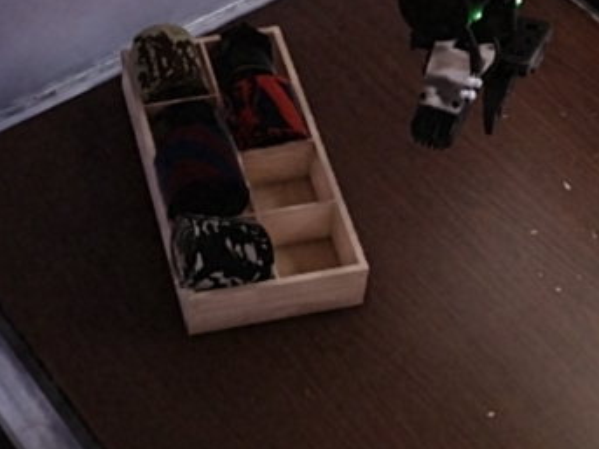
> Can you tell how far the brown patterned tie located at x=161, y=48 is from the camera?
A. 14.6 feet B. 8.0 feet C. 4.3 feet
C
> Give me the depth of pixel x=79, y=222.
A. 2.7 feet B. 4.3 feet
B
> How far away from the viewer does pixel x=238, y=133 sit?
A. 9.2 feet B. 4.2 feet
B
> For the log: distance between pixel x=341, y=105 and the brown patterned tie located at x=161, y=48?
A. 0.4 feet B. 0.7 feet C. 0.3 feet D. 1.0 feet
B
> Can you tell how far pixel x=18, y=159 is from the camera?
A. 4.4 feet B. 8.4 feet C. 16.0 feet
A
